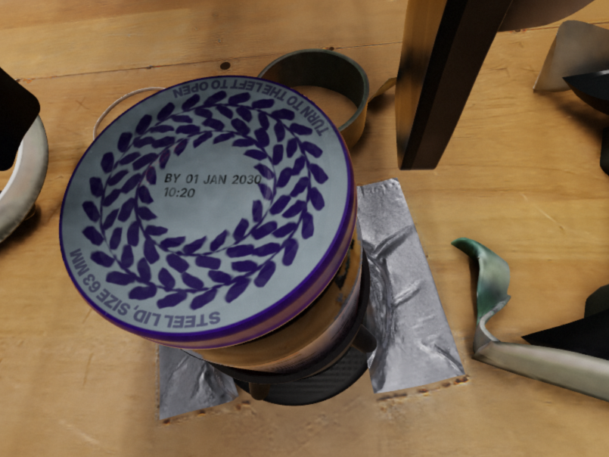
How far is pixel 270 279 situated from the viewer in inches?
2.47

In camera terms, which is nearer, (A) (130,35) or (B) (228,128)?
(B) (228,128)

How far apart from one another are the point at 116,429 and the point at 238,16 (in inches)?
13.27

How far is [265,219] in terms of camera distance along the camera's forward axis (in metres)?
0.069

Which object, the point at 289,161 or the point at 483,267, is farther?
the point at 483,267

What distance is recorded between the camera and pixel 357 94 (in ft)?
0.804

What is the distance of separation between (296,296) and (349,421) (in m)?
0.140

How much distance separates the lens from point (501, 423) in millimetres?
159

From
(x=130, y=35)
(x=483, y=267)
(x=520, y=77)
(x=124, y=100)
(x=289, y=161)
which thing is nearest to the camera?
(x=289, y=161)

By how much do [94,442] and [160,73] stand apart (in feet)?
0.910

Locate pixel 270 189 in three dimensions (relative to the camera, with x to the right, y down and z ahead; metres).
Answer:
(-0.007, -0.008, 0.072)

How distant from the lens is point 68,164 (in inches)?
10.47

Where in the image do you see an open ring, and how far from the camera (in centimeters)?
[333,65], 24.8 centimeters

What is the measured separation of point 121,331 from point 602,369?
0.783 ft

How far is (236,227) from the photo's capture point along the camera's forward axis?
69 mm

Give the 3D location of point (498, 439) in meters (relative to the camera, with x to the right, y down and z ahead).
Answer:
(0.094, 0.102, 0.157)

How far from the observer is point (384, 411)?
16.8cm

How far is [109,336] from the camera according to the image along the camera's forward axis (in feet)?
0.665
